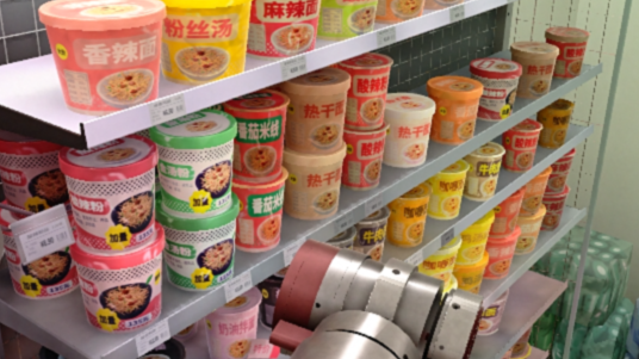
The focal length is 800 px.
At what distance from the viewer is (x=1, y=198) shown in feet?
3.672

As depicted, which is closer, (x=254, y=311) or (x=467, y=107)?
(x=254, y=311)

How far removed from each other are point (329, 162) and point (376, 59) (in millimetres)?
218

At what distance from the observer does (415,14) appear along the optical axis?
4.250 ft

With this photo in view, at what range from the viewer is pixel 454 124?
5.118 ft

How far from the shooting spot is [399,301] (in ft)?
2.064

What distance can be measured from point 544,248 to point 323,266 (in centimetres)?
152.1

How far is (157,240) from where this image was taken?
0.972 m

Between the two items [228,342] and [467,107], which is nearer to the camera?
[228,342]

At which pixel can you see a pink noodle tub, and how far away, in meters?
(92, 74), 0.844 meters

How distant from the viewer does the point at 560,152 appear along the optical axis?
2.012 m

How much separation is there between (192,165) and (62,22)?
25.5cm

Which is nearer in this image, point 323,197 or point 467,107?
point 323,197

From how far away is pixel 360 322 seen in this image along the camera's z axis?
598mm

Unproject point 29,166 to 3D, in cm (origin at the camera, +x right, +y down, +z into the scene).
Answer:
(-35.3, -1.6, 97.3)

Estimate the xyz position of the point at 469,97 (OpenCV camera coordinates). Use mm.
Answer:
(289, -159, 1533)

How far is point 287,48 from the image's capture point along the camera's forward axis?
1.071 metres

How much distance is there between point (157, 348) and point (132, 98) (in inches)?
14.93
